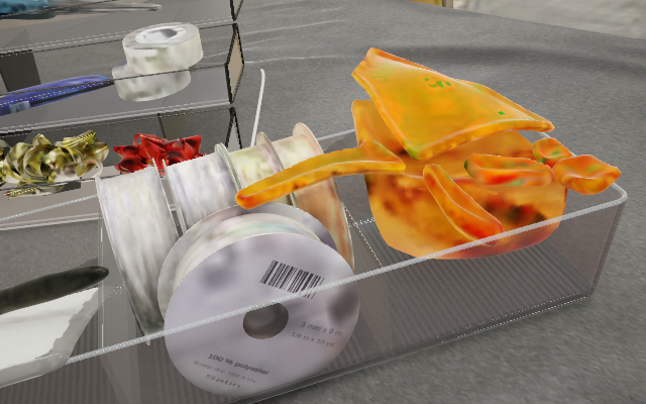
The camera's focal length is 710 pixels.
the black pen near 21,298 camera depth: 31.0 centimetres.
the gold gift bow near 86,150 distance from lens: 47.8 centimetres.
true distance the crumpled orange material near 466,189 to the gold gift bow near 86,150: 27.9 centimetres.
camera-to-crumpled orange material near 466,189 distance: 31.2 centimetres.
extra depth of the clear tape roll near 174,43 over point 526,349: 18.6 centimetres.
est. distance the black pen near 21,298 to the clear tape roll near 174,43: 24.2 centimetres.
